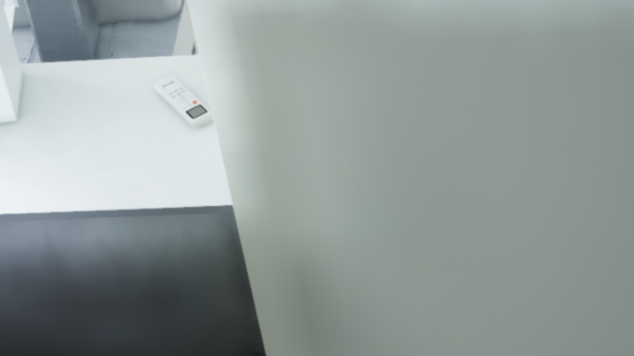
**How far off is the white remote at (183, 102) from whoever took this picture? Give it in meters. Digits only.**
4.04

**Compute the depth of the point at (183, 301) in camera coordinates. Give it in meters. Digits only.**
4.01

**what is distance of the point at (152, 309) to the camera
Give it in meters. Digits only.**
4.04

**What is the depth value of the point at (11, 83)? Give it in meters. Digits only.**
4.09

